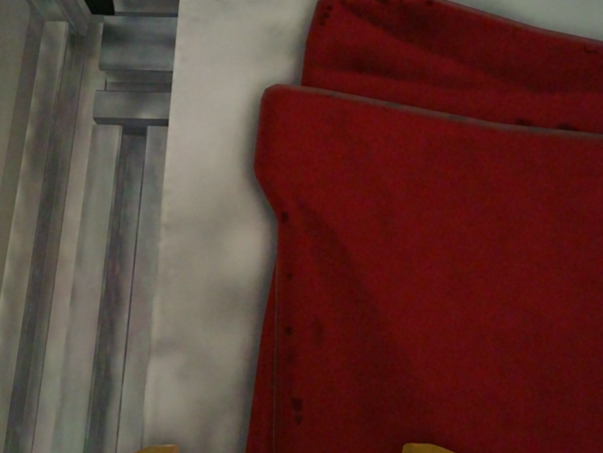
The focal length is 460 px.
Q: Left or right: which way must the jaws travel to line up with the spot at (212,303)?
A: Left.
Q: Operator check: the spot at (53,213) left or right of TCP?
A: Left.
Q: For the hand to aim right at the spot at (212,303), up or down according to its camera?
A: Up.
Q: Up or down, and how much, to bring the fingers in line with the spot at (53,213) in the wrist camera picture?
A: Up 0.4 in.
